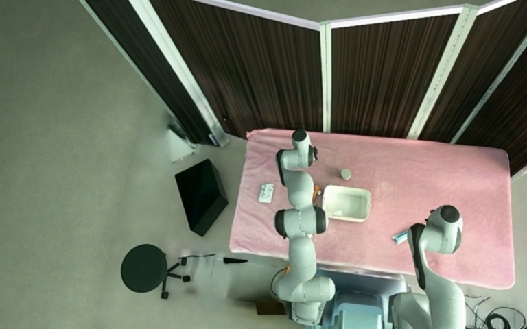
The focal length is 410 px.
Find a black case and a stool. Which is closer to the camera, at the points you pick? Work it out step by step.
Black case: pixel (206, 200), depth: about 284.8 cm
Stool: pixel (139, 277), depth: about 251.9 cm
Depths: 251.9 < 284.8
Answer: stool
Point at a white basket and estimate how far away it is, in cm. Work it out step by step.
Pixel: (337, 199)
Edges: (322, 200), (369, 206)
Size in the image = sqrt((369 - 322)^2 + (206 - 200)^2) = 47 px
Real size: about 24.6 cm
Distance from the camera = focal length * real size / size in the image = 410 * 24.6 / 47 = 214.6 cm
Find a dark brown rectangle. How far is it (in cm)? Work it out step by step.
Pixel: (270, 306)
Edges: (256, 308), (285, 308)
Size in the image = 285 - 256 = 29 px
Real size: about 19.7 cm
Distance from the camera = focal length * real size / size in the image = 410 * 19.7 / 29 = 278.5 cm
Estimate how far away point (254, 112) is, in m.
2.535
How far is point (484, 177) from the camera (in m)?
2.140
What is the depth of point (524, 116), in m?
2.054
